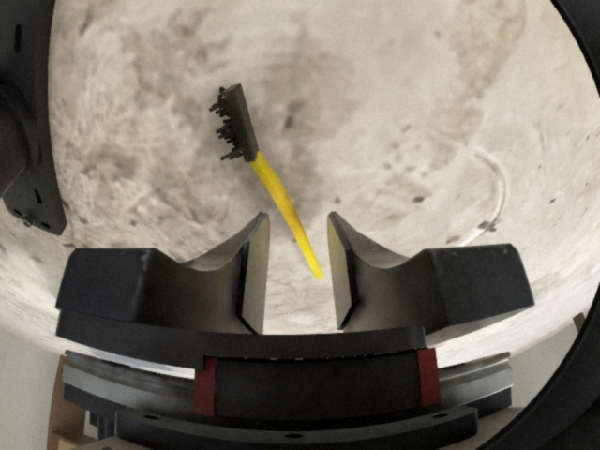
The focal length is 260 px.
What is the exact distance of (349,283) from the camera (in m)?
0.086

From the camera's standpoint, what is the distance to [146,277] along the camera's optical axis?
0.033 meters

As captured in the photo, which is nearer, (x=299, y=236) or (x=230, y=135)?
(x=230, y=135)

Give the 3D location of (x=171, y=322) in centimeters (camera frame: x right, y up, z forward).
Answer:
(-2.2, -1.7, 4.0)

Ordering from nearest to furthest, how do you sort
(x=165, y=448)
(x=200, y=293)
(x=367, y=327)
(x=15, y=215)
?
(x=165, y=448)
(x=200, y=293)
(x=367, y=327)
(x=15, y=215)

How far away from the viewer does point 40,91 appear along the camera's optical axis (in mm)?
72

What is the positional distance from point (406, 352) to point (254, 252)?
0.082 metres

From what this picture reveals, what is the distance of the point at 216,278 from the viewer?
0.213ft

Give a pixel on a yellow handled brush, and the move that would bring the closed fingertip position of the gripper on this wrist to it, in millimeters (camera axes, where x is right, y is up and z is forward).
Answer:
[243,129], offset (-22, 31, -42)

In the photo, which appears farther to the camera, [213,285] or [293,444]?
[213,285]

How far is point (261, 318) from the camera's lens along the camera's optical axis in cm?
11.8

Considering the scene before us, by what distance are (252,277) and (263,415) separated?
0.077 m

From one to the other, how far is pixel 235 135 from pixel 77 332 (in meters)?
0.099

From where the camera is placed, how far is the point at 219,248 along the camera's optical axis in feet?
0.305

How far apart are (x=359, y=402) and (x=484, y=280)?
0.025 meters

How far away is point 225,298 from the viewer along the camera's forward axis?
72 mm

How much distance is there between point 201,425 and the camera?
0.089 ft

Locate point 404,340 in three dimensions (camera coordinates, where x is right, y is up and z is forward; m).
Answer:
(0.013, -0.014, 0.028)
